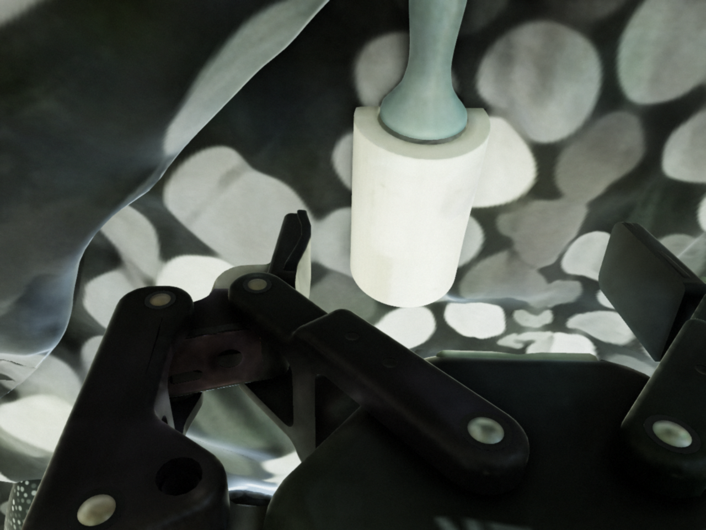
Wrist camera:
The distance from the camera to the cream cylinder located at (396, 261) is twenty-seven centimetres.
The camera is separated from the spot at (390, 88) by twenty-four centimetres.
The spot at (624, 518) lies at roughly seven centimetres from the camera.
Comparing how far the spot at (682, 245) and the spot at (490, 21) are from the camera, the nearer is the spot at (490, 21).
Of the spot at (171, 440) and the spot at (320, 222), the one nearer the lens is the spot at (171, 440).
